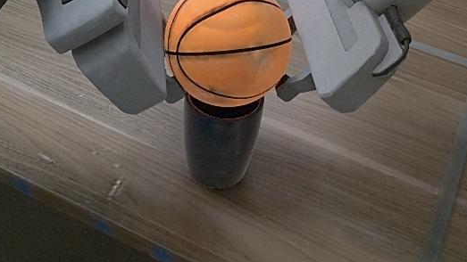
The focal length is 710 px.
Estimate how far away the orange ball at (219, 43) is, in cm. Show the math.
Physical span ≈ 11.6 cm
Opposite edges: (164, 43), (291, 43)
Apparent span = 291 − 164 = 127 px
Distance from the camera = focal length × physical span / apparent span = 710 × 11.6 / 127 = 64.9 cm
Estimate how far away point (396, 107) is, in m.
0.901
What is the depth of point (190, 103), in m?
0.695
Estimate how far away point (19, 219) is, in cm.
175.1
